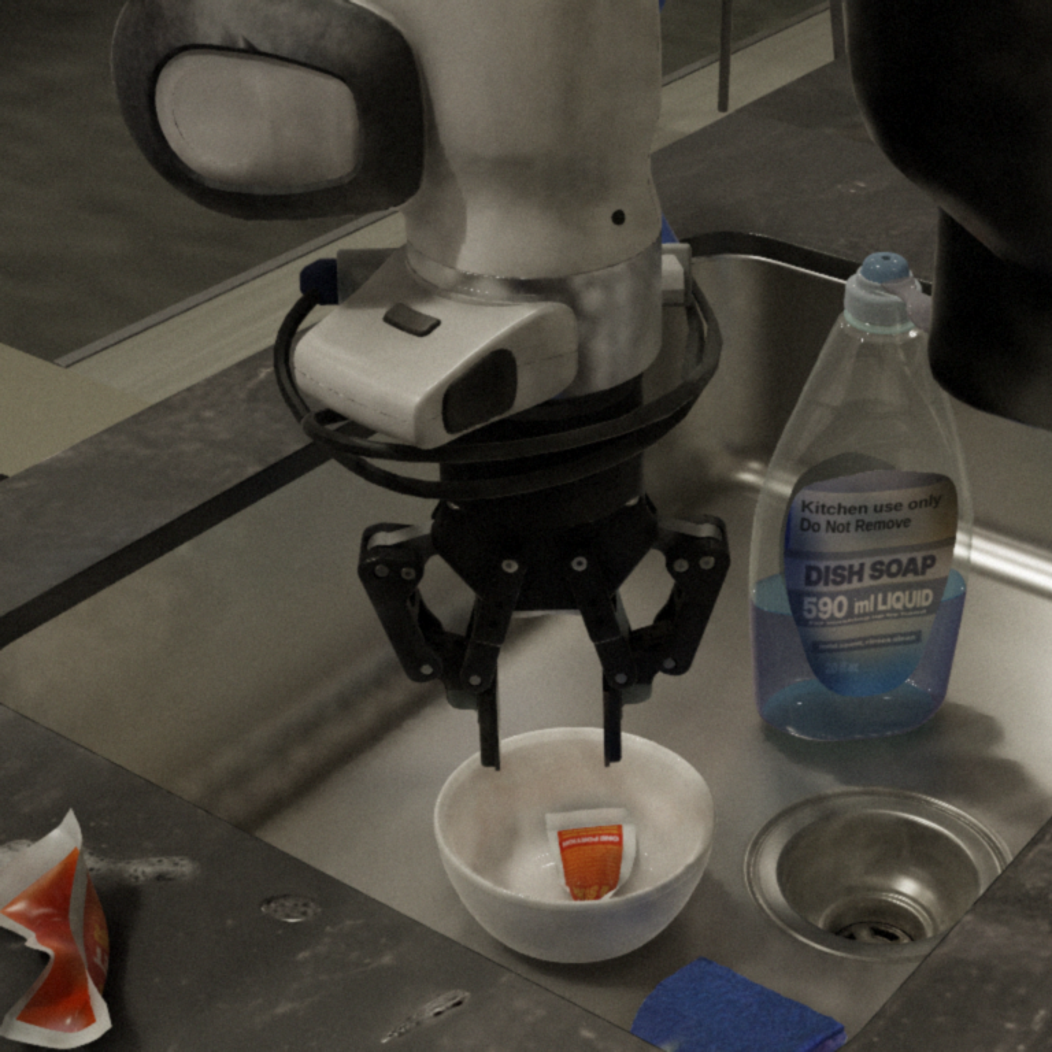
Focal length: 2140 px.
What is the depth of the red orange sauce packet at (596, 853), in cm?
92.8
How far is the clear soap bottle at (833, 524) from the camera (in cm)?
100.2
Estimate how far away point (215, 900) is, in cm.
70.4
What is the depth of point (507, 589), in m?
0.796
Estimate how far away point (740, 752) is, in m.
1.021
